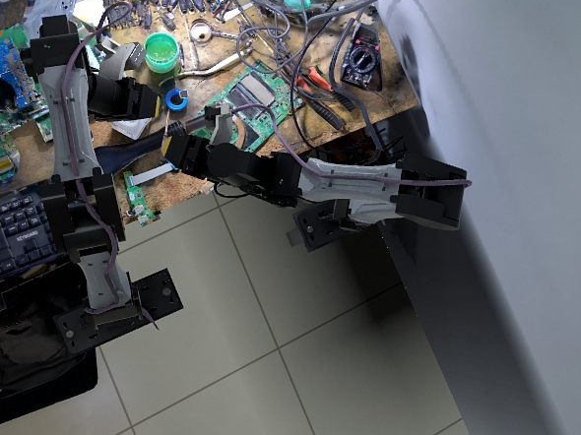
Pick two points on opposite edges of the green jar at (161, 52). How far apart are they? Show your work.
Actual span: about 7.6 cm
Edge pixels: (161, 32), (161, 72)
Apparent span = 72 - 32 = 40 px
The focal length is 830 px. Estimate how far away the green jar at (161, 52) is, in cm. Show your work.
Distance = focal length * actual span / apparent span = 830 * 7.6 / 40 = 157.7 cm
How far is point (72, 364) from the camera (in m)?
2.05
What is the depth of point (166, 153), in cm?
138.9
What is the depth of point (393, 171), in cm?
122.7
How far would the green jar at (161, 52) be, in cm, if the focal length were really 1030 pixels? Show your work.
Distance = focal length * actual span / apparent span = 1030 * 7.6 / 40 = 195.7 cm
